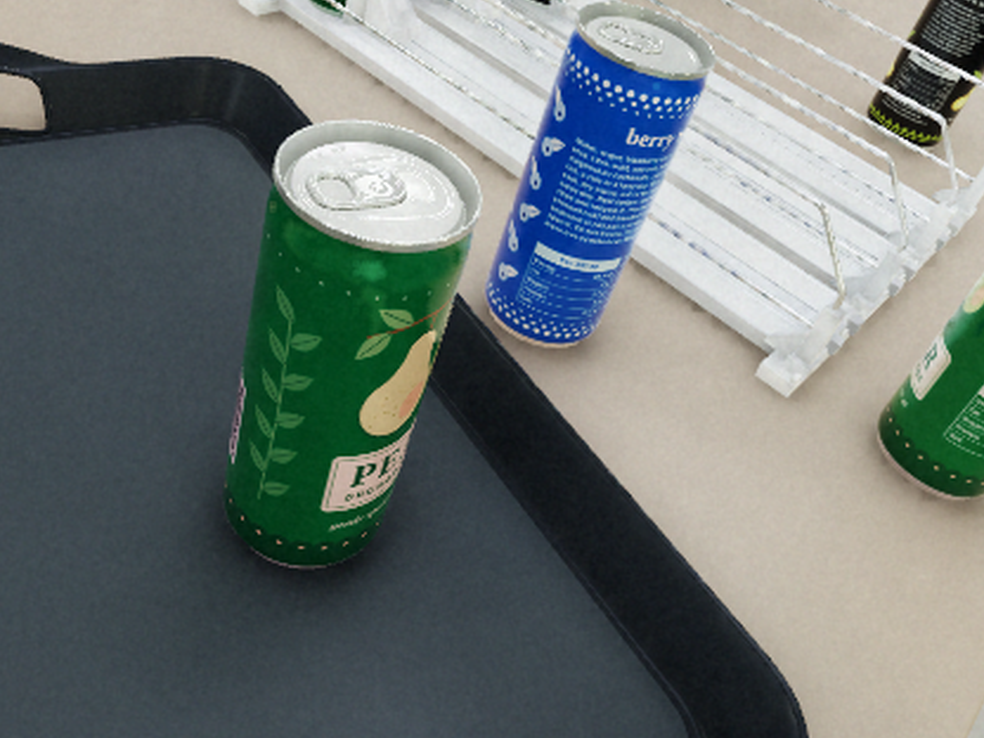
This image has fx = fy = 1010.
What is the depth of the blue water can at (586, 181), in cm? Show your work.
Physical size ≈ 13.9 cm
Edges: (520, 340), (657, 12)
Size in pixels = √((657 − 520)² + (340 − 12)²) = 355 px
Distance = focal length × physical size / size in pixels = 1010 × 13.9 / 355 = 39.5 cm
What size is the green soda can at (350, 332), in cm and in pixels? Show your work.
Physical size ≈ 13.3 cm
Edges: (308, 567), (388, 125)
Size in pixels = √((388 − 308)² + (567 − 125)²) = 449 px
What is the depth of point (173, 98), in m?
0.474
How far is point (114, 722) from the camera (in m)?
0.263
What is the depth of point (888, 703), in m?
0.331
